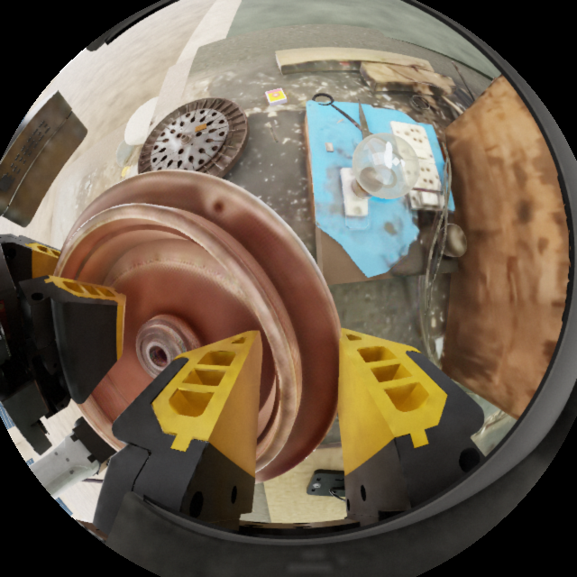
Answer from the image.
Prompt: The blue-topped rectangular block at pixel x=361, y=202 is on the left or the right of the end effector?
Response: right

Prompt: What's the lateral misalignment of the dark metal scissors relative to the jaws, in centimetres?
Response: right by 9.3 centimeters

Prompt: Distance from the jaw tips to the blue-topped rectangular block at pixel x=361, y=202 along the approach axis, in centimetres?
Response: 15.5 centimeters

